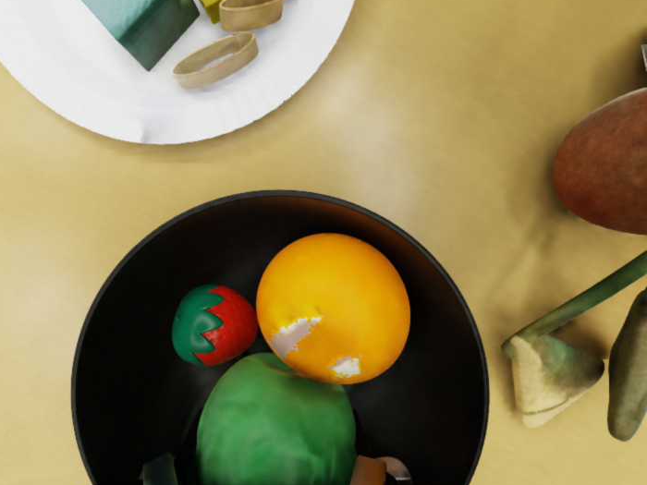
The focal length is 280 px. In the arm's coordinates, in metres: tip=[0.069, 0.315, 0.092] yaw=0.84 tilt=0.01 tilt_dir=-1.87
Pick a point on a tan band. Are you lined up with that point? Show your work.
Tan band: at (245, 14)
Spot straight below the gripper: (280, 393)
Error right in the image: about -0.017 m
Error up in the image: about 0.217 m
Image right, in the arm's axes = (cos(yaw), sin(yaw)) = (cos(0.84), sin(0.84)) = (0.667, 0.745)
Image up, in the arm's axes = (-sin(yaw), cos(yaw)) = (-0.745, 0.667)
Move = error right * image right + error up * image up = -0.017 * (0.667, 0.745) + 0.217 * (-0.745, 0.667) = (-0.173, 0.132) m
Goal = tip + move = (0.069, 0.315) + (-0.173, 0.132) = (-0.104, 0.447) m
Distance to move = sqrt((-0.173)^2 + 0.132^2) = 0.218 m
Lined up (within 0.02 m)? 0.218 >= 0.02, so no
